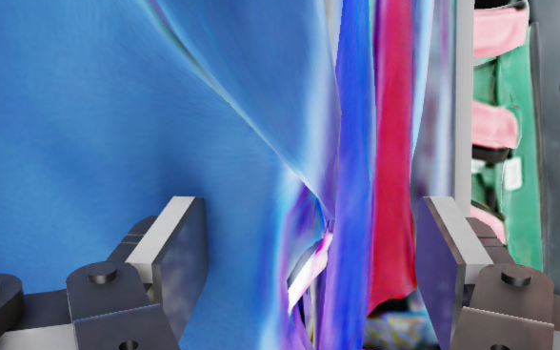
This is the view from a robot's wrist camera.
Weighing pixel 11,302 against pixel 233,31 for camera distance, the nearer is pixel 11,302.
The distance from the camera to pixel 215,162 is 149 millimetres.
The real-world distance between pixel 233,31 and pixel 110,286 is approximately 57 millimetres.
